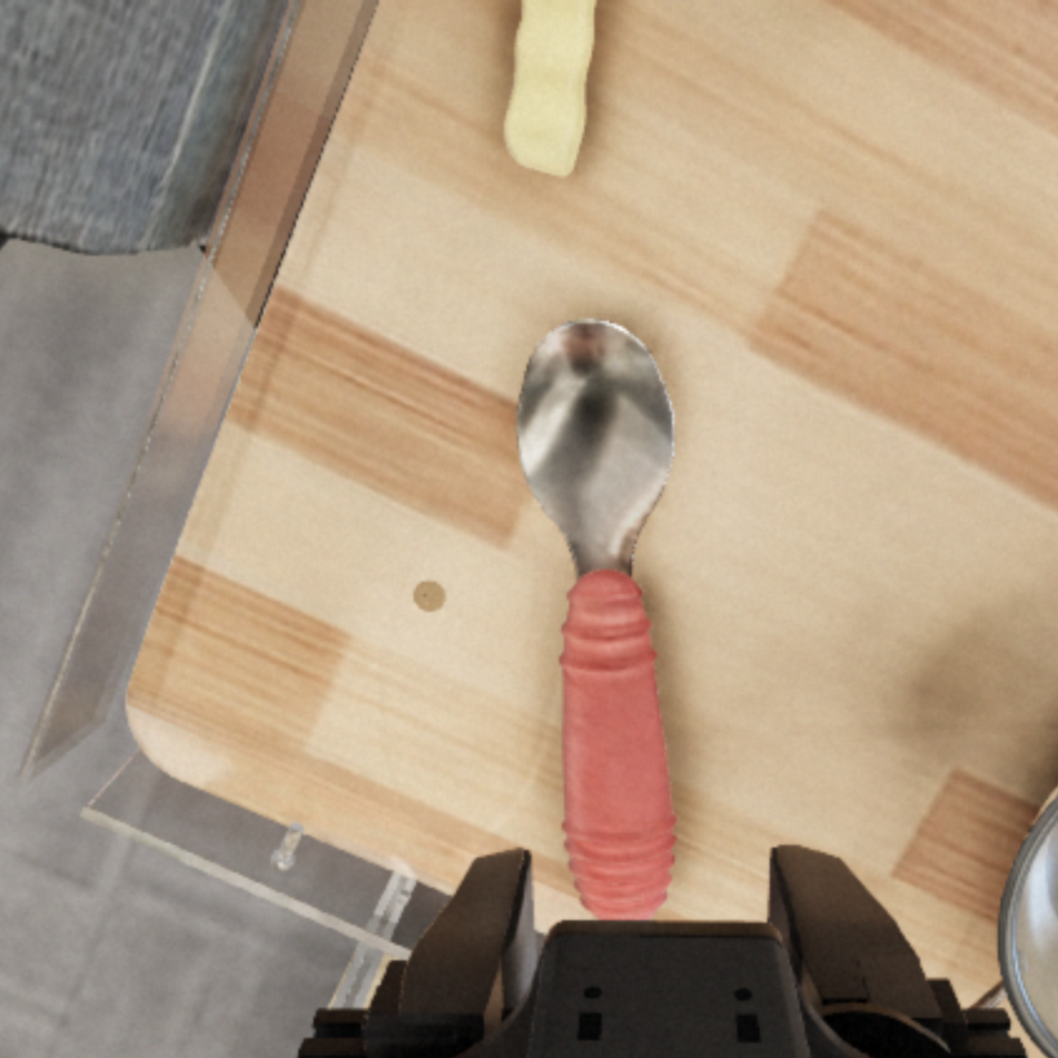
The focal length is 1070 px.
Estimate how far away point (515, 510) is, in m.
0.224
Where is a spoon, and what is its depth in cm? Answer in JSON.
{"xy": [585, 485], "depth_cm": 22.0}
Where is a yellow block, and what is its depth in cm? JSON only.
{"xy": [557, 73], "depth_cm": 19.1}
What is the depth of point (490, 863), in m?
0.180
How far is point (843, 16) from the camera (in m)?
0.197
